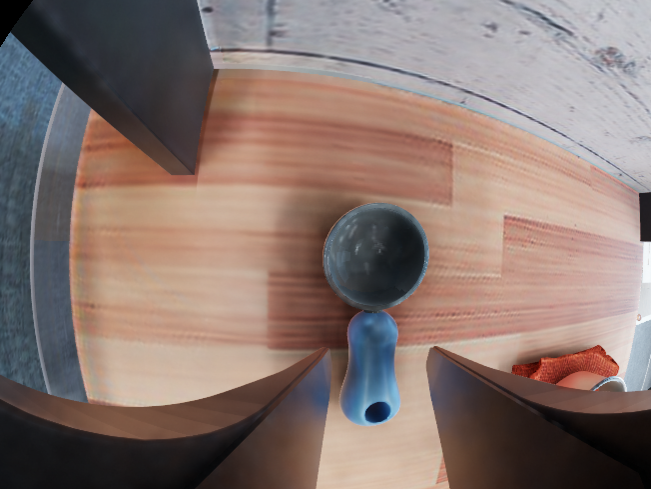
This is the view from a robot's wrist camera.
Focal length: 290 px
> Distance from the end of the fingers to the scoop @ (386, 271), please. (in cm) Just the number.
3.2
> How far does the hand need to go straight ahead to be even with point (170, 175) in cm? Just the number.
2.8
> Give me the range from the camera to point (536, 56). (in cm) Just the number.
7.2
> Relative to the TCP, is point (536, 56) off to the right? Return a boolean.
true
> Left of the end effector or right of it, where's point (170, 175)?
left
